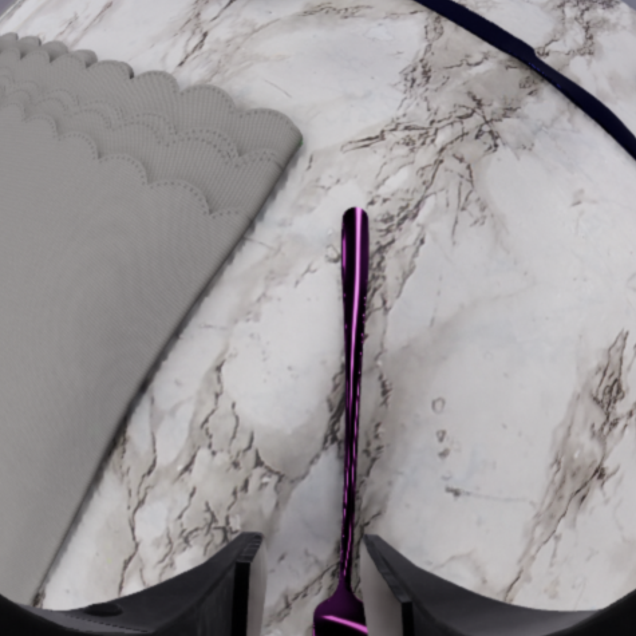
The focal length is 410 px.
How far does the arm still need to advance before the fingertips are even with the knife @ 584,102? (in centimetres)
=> 13.9 centimetres
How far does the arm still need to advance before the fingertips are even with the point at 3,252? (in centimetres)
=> 9.4 centimetres
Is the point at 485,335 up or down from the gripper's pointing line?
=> up
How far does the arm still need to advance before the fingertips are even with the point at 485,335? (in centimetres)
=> 6.7 centimetres
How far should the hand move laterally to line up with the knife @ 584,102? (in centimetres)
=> 14.8 centimetres right
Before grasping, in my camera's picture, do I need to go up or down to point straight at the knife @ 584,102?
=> up
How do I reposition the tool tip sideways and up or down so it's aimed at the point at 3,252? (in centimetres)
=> 15.9 centimetres left, 6.5 centimetres up
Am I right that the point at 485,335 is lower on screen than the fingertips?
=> no
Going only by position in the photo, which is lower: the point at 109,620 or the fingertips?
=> the point at 109,620
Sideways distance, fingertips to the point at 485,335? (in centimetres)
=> 6.9 centimetres right
